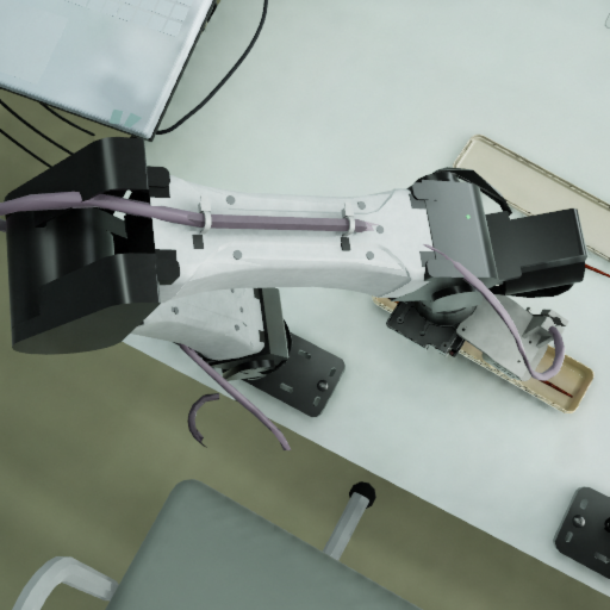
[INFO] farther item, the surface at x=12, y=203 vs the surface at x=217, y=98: the surface at x=217, y=98
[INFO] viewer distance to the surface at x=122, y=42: 76.2 cm
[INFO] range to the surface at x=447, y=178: 49.8 cm
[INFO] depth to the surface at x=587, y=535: 71.0 cm
